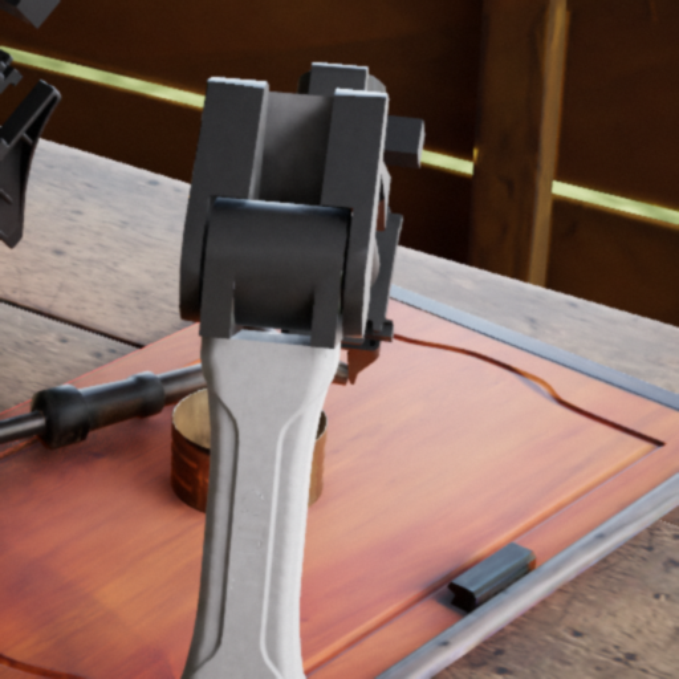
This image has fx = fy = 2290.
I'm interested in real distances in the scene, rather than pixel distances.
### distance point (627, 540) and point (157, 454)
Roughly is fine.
About 0.3 metres.

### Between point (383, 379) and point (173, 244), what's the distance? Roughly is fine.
About 0.3 metres.

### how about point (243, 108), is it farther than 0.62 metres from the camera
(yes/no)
Yes.

